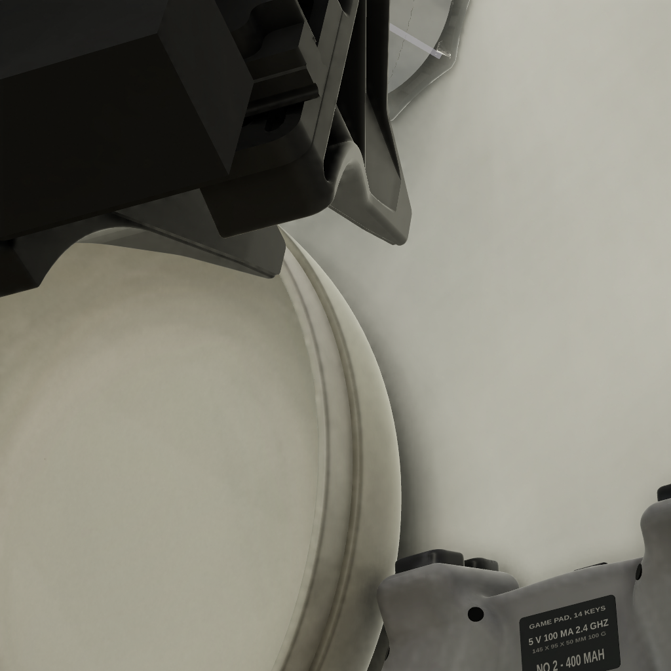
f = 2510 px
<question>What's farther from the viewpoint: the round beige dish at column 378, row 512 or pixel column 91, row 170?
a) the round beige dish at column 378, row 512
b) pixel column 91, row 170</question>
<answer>a</answer>
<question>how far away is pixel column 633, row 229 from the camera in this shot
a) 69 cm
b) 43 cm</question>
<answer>a</answer>
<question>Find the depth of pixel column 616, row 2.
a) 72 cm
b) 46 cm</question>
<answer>a</answer>
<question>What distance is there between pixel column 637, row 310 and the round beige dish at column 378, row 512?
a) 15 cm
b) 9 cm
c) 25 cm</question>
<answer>b</answer>
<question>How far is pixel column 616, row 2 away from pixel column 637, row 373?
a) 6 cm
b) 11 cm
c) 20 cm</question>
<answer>b</answer>
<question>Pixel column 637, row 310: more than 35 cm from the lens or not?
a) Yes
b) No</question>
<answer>a</answer>
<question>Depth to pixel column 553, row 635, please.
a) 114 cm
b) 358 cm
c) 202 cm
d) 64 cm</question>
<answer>d</answer>
